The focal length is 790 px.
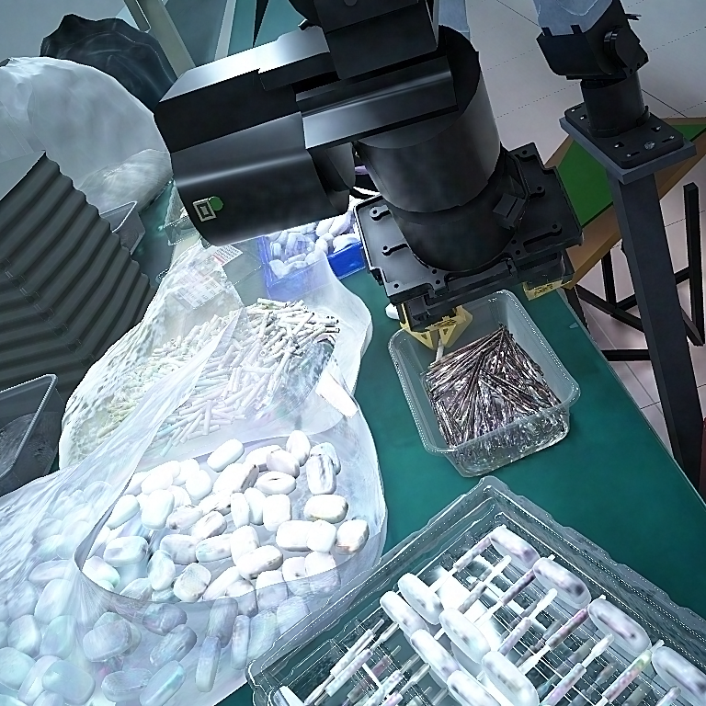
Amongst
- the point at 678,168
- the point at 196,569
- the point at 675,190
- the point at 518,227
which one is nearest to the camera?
the point at 518,227

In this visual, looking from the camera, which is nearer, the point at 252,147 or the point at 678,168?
the point at 252,147

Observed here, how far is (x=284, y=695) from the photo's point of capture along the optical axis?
43.9cm

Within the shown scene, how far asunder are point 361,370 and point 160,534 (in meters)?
0.23

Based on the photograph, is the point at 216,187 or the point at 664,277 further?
the point at 664,277

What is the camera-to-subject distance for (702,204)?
6.866ft

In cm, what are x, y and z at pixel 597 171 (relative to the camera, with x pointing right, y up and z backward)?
(46.4, 34.5, -149.4)

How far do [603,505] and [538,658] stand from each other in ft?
0.46

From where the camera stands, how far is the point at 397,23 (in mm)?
258

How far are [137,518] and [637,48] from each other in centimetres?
69.4

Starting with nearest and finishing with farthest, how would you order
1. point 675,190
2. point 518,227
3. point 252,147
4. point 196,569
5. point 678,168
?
point 252,147, point 518,227, point 196,569, point 678,168, point 675,190

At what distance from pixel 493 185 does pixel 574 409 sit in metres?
0.30

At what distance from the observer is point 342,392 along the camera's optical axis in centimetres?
64.3

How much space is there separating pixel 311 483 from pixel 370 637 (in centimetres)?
18.0

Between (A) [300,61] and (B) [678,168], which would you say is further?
(B) [678,168]

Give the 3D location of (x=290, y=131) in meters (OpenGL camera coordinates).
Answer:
(-0.024, 0.085, -0.304)

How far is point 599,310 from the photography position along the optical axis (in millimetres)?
1913

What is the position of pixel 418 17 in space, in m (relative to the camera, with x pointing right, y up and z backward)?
(0.021, 0.109, -0.256)

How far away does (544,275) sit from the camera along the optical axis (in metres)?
0.39

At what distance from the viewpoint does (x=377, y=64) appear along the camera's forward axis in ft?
0.87

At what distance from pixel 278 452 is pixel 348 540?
0.13m

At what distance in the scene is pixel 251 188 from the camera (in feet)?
1.03

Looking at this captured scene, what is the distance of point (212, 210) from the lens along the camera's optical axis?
31.9cm
